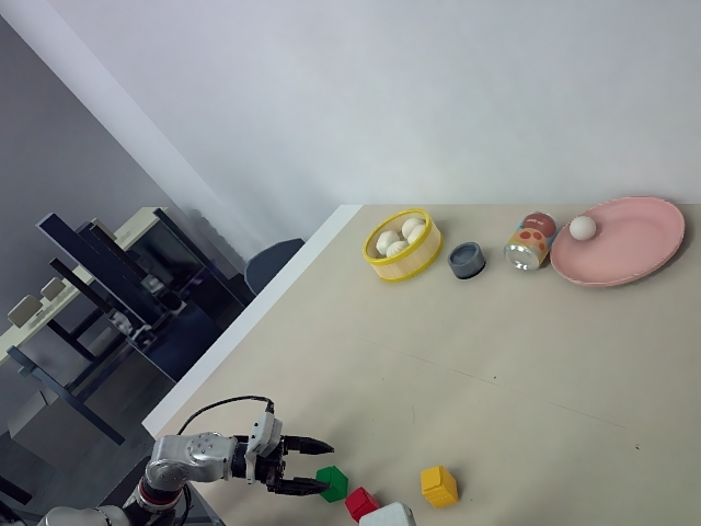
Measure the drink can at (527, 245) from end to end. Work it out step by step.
Actual span ≈ 10.6 cm
Endpoints: (514, 266), (549, 214)
Apparent span = sqrt((549 - 514)^2 + (266 - 214)^2) = 63 px
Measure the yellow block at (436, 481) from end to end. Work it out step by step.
Actual span ≈ 5.1 cm
Endpoints: (432, 467), (445, 506)
Apparent span = sqrt((445 - 432)^2 + (506 - 467)^2) = 41 px
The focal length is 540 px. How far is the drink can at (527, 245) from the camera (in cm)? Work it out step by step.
Depth = focal length * actual span / apparent span = 540 * 10.6 / 63 = 90.9 cm
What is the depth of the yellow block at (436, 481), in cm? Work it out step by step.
Depth = focal length * actual span / apparent span = 540 * 5.1 / 41 = 67.2 cm
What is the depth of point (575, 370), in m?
0.74
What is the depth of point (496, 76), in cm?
89.6
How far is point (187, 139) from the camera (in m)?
2.04
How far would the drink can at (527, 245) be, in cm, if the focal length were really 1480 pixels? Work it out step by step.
Depth = focal length * actual span / apparent span = 1480 * 10.6 / 63 = 249.0 cm
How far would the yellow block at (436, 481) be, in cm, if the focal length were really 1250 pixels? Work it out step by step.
Depth = focal length * actual span / apparent span = 1250 * 5.1 / 41 = 155.5 cm
